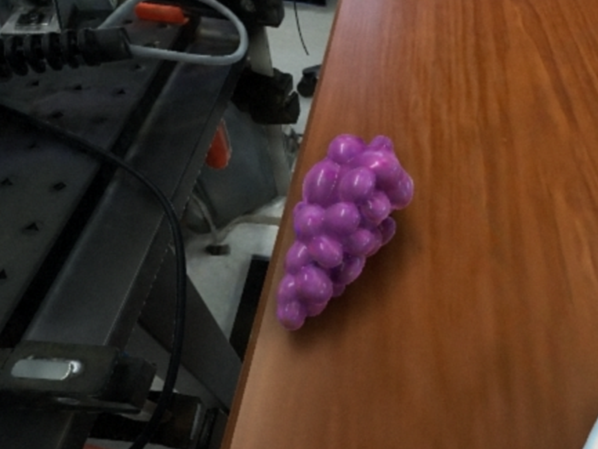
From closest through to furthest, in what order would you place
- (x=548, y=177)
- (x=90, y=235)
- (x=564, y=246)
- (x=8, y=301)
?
(x=564, y=246)
(x=548, y=177)
(x=8, y=301)
(x=90, y=235)

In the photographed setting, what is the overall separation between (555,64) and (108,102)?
0.285 metres

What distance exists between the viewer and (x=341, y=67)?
0.242 m

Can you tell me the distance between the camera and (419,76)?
0.234 meters

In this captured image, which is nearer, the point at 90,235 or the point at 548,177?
the point at 548,177

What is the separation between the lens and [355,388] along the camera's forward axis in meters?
0.141

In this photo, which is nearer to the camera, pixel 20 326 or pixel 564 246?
pixel 564 246

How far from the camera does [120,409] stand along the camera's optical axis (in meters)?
0.168

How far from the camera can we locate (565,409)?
128 mm

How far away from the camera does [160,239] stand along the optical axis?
0.792 ft

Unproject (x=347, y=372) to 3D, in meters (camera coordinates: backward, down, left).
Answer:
(-0.145, 0.051, -0.019)

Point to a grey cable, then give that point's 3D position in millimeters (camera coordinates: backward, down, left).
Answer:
(231, 58), at (-278, -108, 40)

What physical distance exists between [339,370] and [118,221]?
15.3 centimetres

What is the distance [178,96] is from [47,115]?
0.071 m

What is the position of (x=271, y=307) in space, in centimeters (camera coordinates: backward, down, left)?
(-16.1, 3.1, 0.8)

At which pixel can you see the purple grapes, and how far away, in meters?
(372, 176), 0.141 meters

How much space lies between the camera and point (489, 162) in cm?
19.3

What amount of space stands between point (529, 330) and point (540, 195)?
0.071 metres

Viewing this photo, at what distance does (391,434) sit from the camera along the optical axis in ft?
0.434
